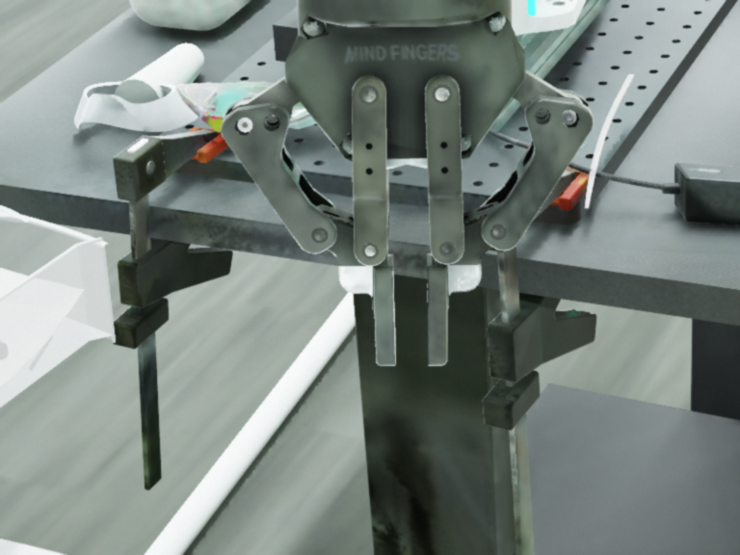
Which is nearer in depth, pixel column 175, row 330 or pixel column 703, row 235? Tell me briefly. Answer: That would be pixel column 703, row 235.
Tell me the distance from the viewpoint to pixel column 739, row 536. (Unit: centimetres) No need to be exact. Tell me briefly. Answer: It's about 186 cm away.
Check whether pixel column 213, row 37 lies at a greater depth than pixel column 341, row 418. Answer yes or no. Answer: No.
Please compare pixel column 499, row 212 and pixel column 457, row 360 and say which is nearer to the camera. Tell me briefly. Answer: Pixel column 499, row 212 is closest.
How far does pixel column 175, row 330 sit from pixel column 341, row 418, in centimetres? No need to be exact. Tell me briefly. Answer: approx 31 cm
How far apart, point to point, are pixel column 739, row 536 and pixel column 499, row 212, in centimetres? No need to be exact. Tell me briefly. Answer: 120 cm or so.
